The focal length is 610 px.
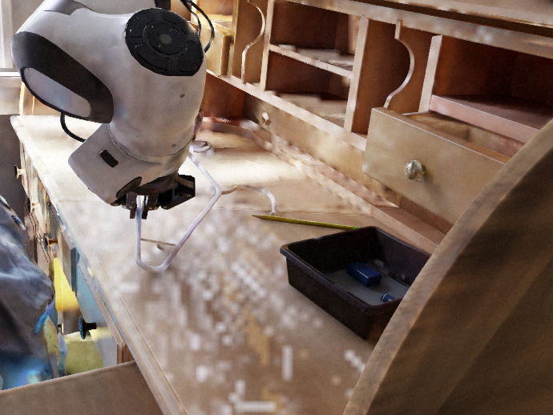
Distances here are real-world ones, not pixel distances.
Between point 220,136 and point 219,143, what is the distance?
0.172 feet

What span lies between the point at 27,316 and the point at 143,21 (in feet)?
1.429

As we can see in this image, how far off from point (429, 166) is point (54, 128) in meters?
0.938

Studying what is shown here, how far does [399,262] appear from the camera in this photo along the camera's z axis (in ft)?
2.644

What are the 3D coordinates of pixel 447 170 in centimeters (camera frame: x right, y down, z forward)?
(17.1, -3.7, 60.6)

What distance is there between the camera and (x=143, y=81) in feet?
1.716

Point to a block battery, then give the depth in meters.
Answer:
(361, 271), 0.793 meters

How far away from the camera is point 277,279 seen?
0.785 meters

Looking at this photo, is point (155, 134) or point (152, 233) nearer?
point (155, 134)

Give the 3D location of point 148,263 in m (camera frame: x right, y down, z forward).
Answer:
(-0.166, 0.072, 0.792)

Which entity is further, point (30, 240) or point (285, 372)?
point (30, 240)

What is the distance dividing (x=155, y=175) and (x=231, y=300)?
0.179 metres

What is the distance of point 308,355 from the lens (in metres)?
0.638

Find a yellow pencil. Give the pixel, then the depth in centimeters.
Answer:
[347,227], 95.1 centimeters

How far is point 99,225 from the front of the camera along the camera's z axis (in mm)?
883

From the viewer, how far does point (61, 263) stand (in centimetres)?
100.7

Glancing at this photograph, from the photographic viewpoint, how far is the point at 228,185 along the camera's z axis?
108.9cm

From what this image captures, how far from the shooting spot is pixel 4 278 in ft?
2.429

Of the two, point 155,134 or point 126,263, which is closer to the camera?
point 155,134

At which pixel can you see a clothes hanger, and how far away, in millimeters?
(217, 187), 953 millimeters
